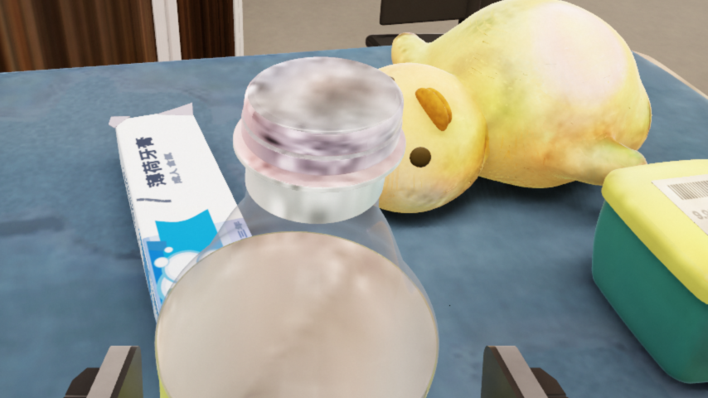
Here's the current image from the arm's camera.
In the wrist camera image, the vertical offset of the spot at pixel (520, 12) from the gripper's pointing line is 7.4 cm up.
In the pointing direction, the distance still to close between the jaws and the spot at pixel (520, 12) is 25.3 cm.
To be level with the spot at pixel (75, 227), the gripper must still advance 22.5 cm.
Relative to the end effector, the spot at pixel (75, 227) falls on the left.
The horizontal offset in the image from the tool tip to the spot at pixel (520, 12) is 13.5 cm right.
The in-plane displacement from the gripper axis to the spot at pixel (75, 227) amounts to 13.2 cm left and 5.1 cm down.
